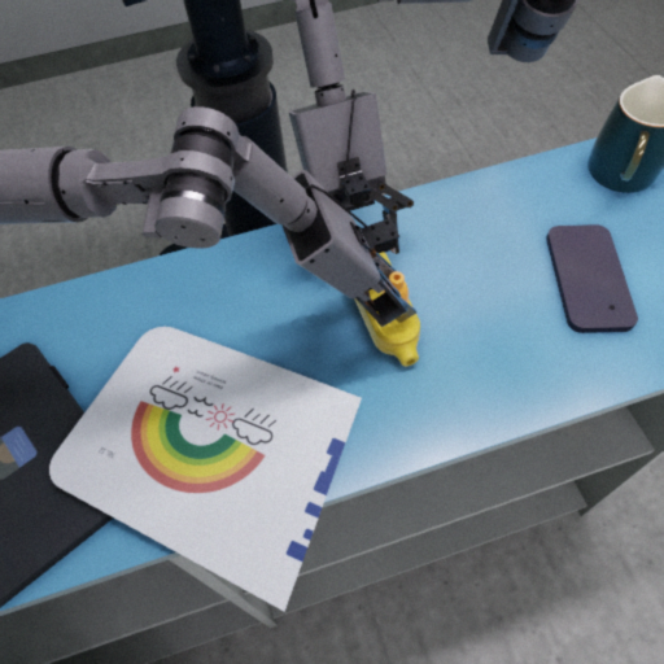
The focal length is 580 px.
### Compare the spot at (396, 68) with the purple phone near (601, 282): which one is closer to the camera?
1: the spot at (396, 68) 2: the purple phone near (601, 282)
2: the purple phone near (601, 282)

### From where the camera is, is the white rainbow sheet near (231, 424) the more distant one compared to the spot at (143, 577)?
1: No 2: Yes
1: No

### So how much further back is the spot at (296, 470) than the spot at (74, 173), then?
1: 18.2in 2: 8.5in 3: 39.0in
2: 8.5in

### Relative to the camera, is the spot at (429, 601) farther off than the spot at (125, 462)?
1: Yes 2: No
1: Yes

### Estimate depth: the spot at (274, 330).
1: 29.1in 2: 52.6in 3: 94.8in 4: 16.1in
1: 29.1in

